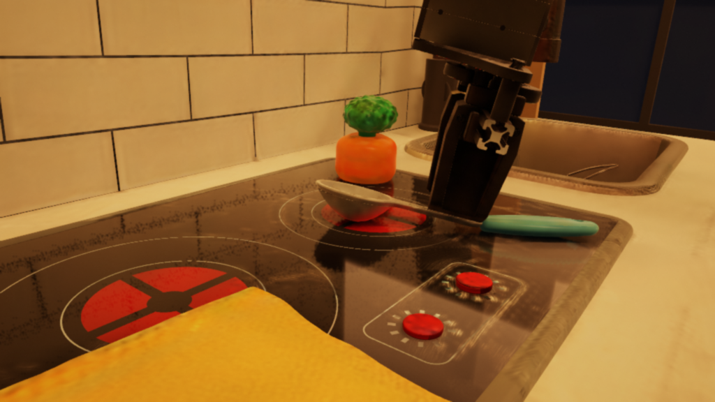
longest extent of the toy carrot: 5.1 cm.
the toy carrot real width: 3.2 cm.
